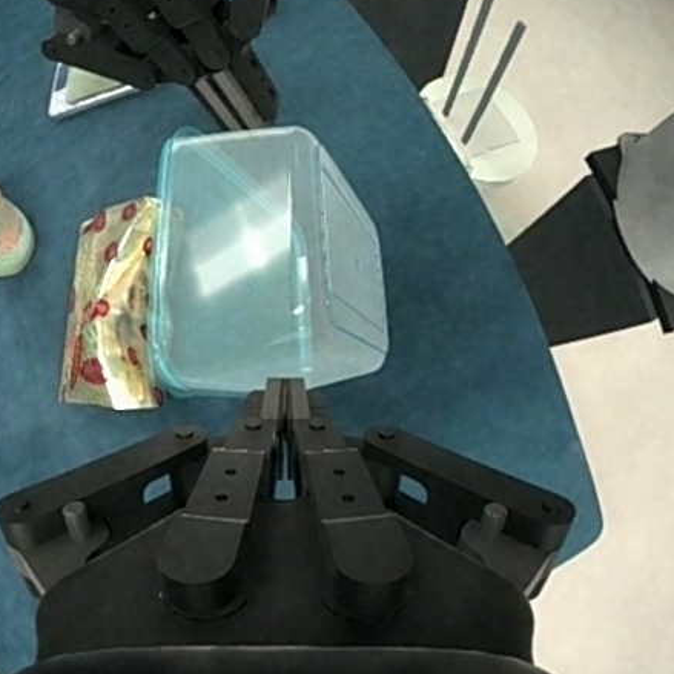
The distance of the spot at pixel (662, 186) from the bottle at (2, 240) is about 0.51 m.
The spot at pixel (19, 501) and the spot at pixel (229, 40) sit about 0.16 m from each other.
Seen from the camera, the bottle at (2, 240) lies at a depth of 0.24 m.
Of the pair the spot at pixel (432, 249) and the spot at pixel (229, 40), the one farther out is the spot at pixel (432, 249).
